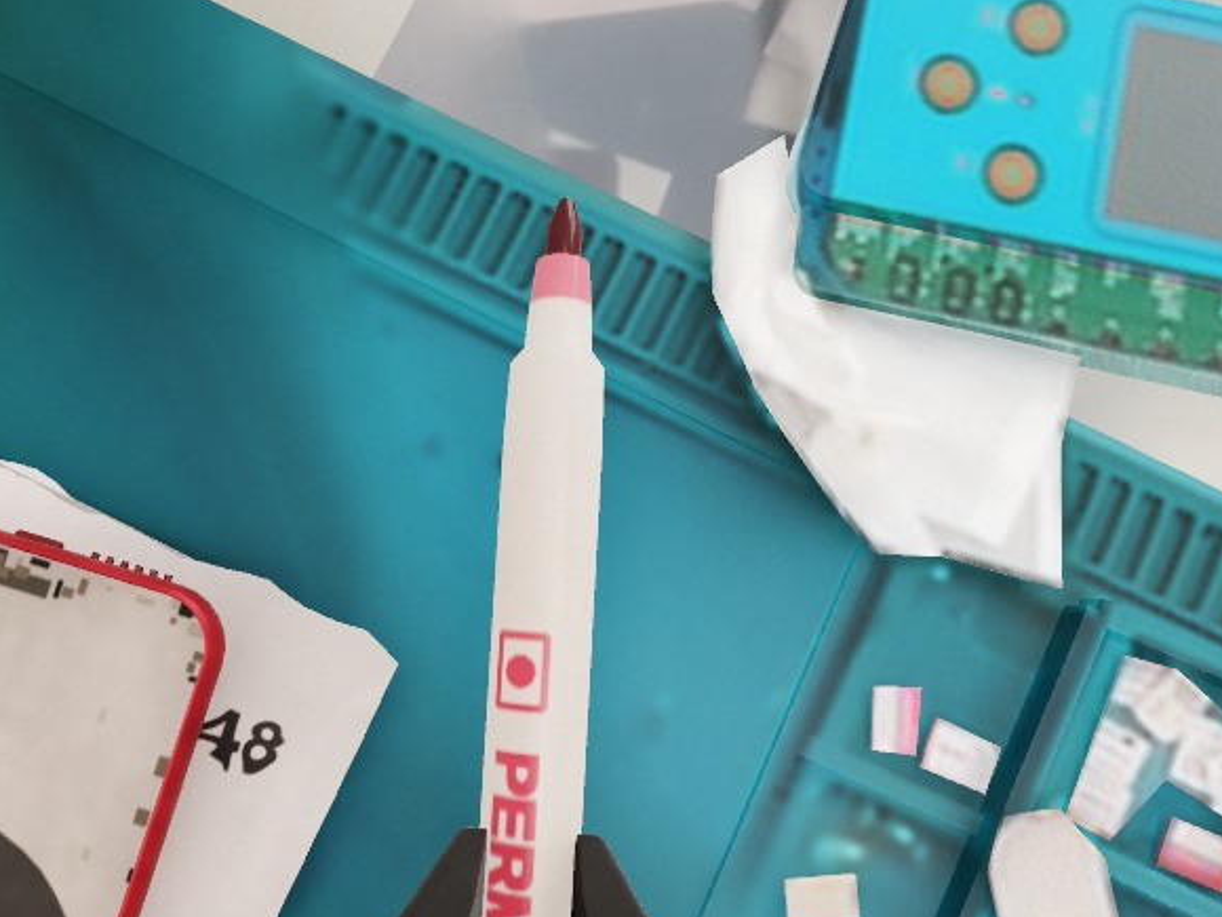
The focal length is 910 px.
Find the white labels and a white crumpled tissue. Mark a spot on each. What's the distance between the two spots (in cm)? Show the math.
White labels: pixel (1204, 766), depth ≈ 15.9 cm
White crumpled tissue: pixel (921, 445), depth ≈ 15.6 cm
Difference across the image ≈ 7.6 cm
Depth difference = 15.9 − 15.6 = 0.3 cm
Distance = √(difference across the image² + depth difference²) = √(7.6² + 0.3²) = 7.6 cm
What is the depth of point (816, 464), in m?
0.159
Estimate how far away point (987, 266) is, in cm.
16.4
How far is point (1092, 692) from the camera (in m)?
0.163
